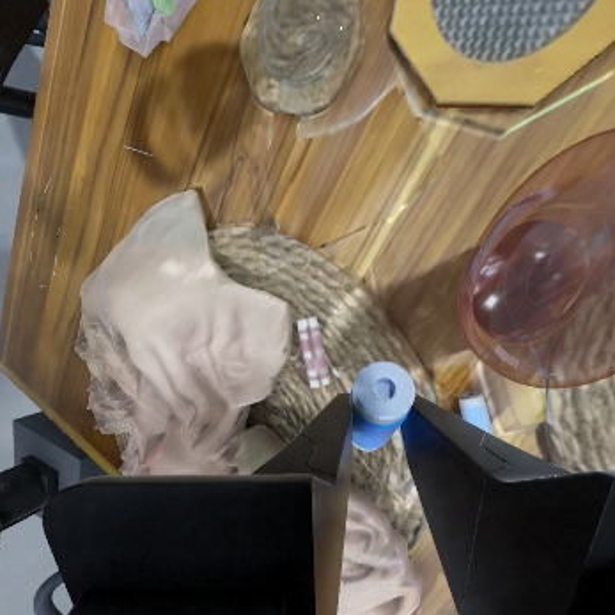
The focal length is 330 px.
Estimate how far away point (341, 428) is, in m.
0.077
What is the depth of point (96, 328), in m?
0.301
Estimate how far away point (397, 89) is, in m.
0.220
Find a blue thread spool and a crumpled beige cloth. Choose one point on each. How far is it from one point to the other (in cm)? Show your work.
Blue thread spool: at (381, 392), depth: about 8.9 cm
Crumpled beige cloth: at (195, 396), depth: about 26.8 cm
Offset in the image plane: about 12.9 cm
Depth offset = 26.8 - 8.9 = 17.9 cm
Straight-line distance = sqrt(offset in the image plane^2 + depth offset^2) = sqrt(12.9^2 + 17.9^2) = 22.1 cm
